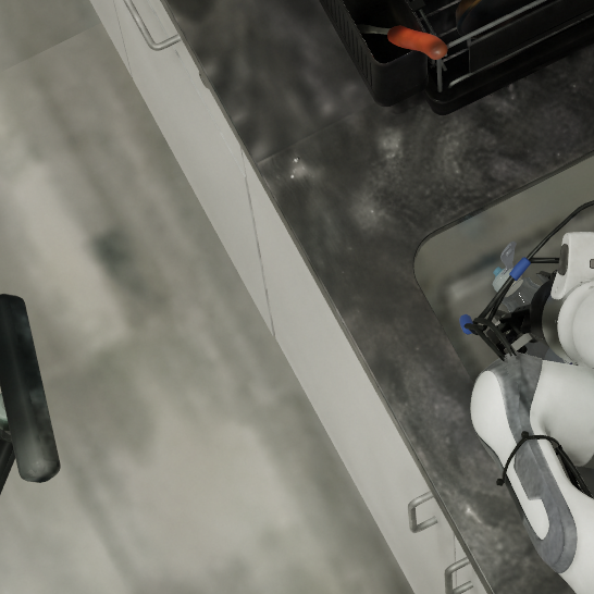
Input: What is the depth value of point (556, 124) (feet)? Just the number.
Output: 13.1
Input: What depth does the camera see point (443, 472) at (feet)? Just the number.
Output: 12.7
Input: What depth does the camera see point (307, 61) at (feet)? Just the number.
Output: 13.2
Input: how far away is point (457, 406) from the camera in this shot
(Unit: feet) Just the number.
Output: 12.8
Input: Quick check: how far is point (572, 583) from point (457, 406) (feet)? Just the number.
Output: 1.1
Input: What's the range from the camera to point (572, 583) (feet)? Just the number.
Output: 11.8
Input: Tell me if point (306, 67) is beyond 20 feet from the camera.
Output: no
